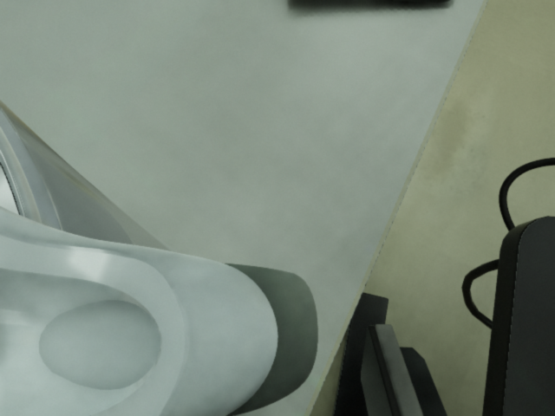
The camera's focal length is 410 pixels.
Operator: What's the depth of the point at column 145, row 179 in this frame? Tell me briefly.
Robot: About 333 mm.
Operator: What's the depth of the point at column 180, row 157 in this frame? Tell me briefly.
Robot: About 337 mm.
Operator: What's the depth of the point at column 277, row 276 in this frame? Tell me briefly.
Robot: About 102 mm.
Operator: What's the depth of the point at column 48, row 247 in this frame? Tell me briefly.
Robot: About 65 mm.
Operator: What's the depth of the point at column 310, row 39 in this frame? Tell me briefly.
Robot: About 363 mm.
Operator: What's the depth of the point at column 93, row 336 in this frame? Tell me briefly.
Robot: About 70 mm.
